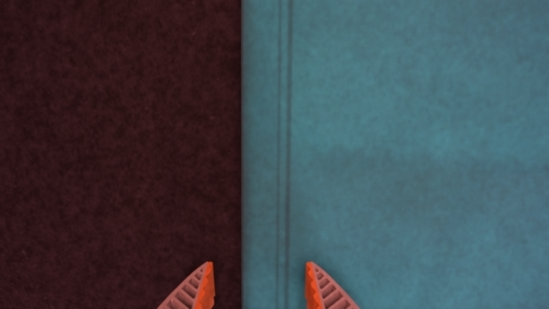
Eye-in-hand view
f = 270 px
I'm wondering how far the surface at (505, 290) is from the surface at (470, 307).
Approximately 1.4 cm
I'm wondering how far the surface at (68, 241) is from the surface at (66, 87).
Approximately 6.8 cm
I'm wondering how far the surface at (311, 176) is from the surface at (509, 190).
Approximately 7.3 cm
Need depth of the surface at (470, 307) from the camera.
Approximately 10.5 cm
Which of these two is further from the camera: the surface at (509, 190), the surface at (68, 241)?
The surface at (68, 241)
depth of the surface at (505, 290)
Approximately 10.3 cm
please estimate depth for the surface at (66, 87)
Approximately 11.4 cm
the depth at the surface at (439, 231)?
Approximately 10.3 cm
